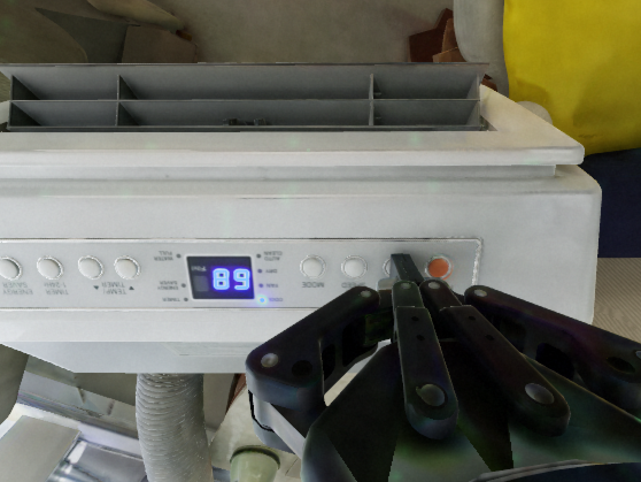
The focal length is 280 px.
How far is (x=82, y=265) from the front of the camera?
0.603 feet

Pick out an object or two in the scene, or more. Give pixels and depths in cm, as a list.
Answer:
- grey exhaust hose (180, 437): 69.7 cm
- desk lamp (253, 472): 81.8 cm

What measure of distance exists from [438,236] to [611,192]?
0.379m

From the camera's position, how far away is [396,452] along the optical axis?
0.062m

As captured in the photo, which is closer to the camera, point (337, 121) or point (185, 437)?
point (337, 121)

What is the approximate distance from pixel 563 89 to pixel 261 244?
1.411ft

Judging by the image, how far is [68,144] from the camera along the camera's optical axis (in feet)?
0.582

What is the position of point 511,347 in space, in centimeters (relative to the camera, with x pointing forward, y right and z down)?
(7.8, 5.5, 3.0)

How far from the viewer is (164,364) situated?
294 millimetres

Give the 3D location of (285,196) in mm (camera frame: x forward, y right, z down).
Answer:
(161, -19, -28)

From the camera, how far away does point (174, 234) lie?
0.174 meters

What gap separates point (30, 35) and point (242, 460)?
981 millimetres

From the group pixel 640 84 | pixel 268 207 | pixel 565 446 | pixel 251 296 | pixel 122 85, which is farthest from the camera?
pixel 640 84

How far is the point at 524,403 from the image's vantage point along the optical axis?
0.206 ft

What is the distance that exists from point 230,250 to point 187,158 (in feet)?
0.195

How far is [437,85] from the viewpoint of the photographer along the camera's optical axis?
19.4cm

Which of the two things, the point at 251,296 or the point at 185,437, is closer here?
the point at 251,296

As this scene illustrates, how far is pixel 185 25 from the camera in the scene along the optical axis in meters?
0.792
